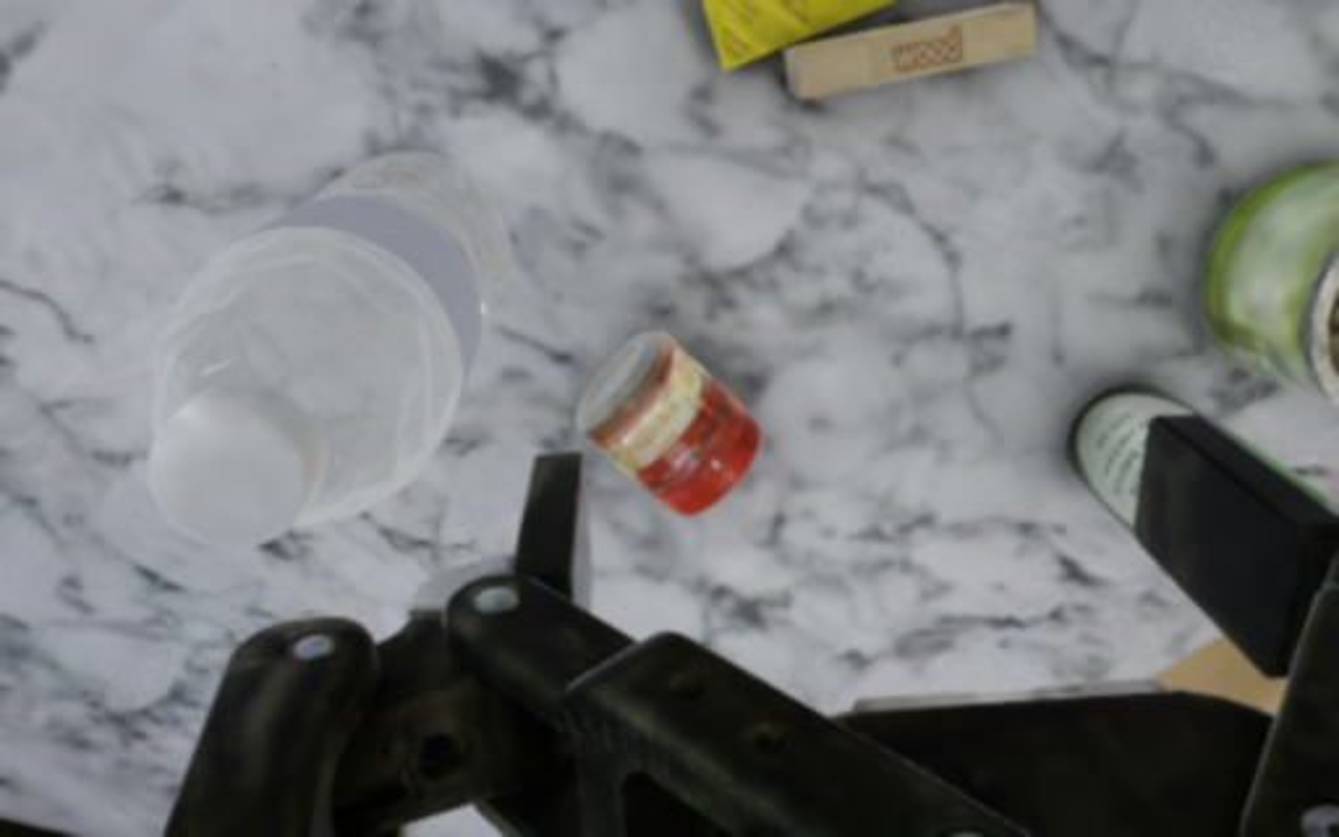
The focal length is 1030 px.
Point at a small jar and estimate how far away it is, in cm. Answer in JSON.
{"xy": [665, 425], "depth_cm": 34.0}
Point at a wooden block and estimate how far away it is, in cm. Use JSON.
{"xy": [801, 64], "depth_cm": 31.9}
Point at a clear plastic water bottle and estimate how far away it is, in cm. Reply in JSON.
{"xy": [354, 317], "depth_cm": 20.0}
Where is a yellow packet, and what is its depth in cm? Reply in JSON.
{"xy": [741, 40], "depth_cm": 33.3}
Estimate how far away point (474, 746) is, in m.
0.109
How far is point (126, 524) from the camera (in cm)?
39.0
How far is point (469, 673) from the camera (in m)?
0.107
